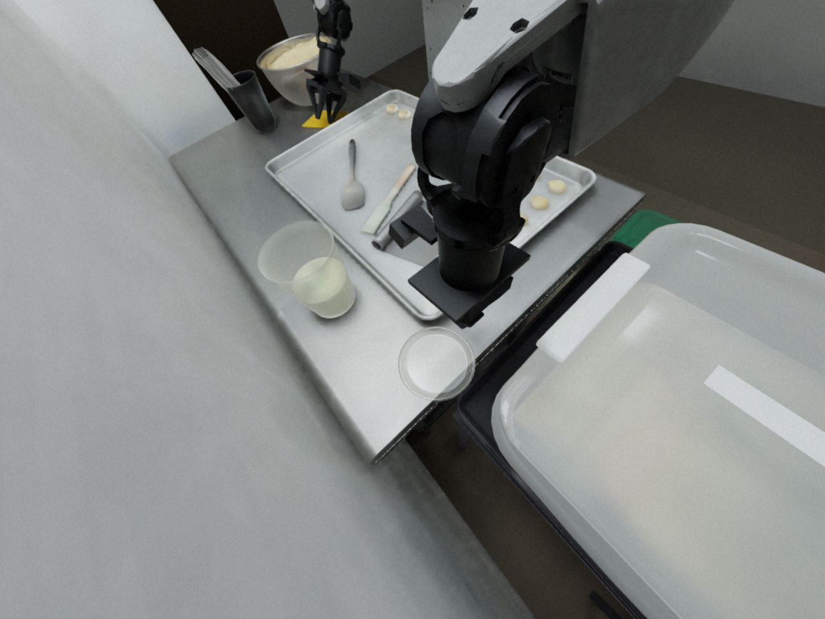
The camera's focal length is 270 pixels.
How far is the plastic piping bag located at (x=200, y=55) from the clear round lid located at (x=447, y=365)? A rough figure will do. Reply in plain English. Close to 39 inches.
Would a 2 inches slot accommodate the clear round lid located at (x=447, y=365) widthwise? no
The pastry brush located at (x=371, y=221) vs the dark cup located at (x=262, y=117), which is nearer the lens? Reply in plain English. The nearer one is the pastry brush.
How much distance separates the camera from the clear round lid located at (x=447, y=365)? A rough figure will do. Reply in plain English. I'd estimate 16 inches.
